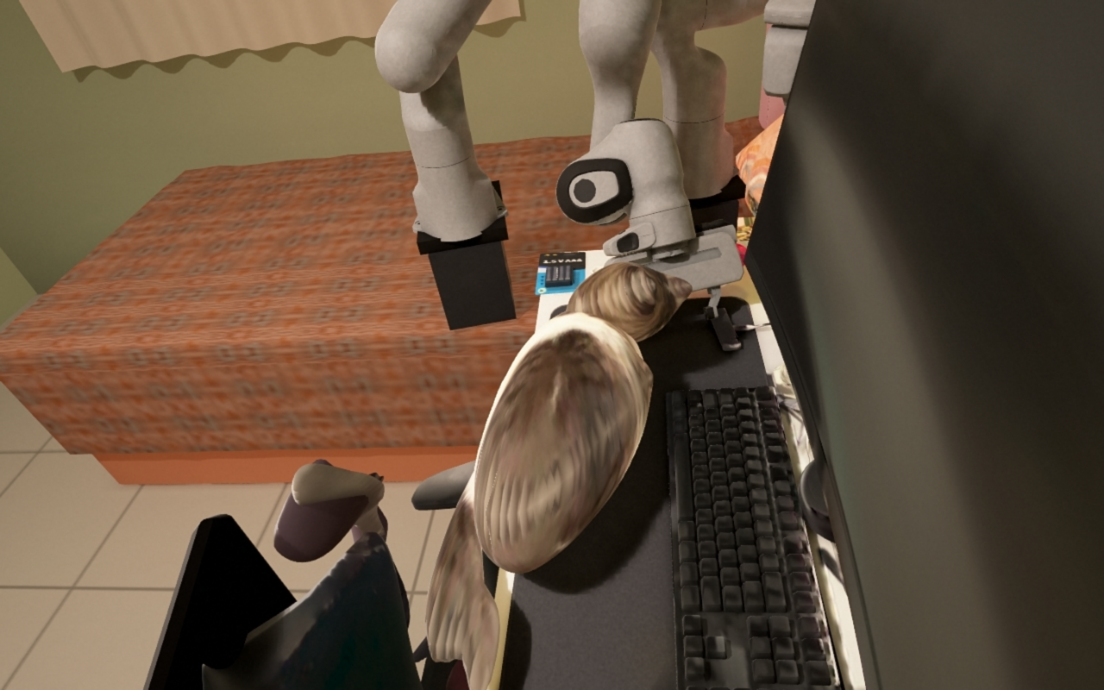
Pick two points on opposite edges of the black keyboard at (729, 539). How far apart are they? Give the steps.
Physical size: about 13.7 cm
Opposite edges: (671, 542), (808, 537)
Size in the image = sqrt((808 - 671)^2 + (542 - 537)^2) = 137 px
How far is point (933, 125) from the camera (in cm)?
44.1
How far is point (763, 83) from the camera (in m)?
0.758
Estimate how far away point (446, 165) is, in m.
1.109
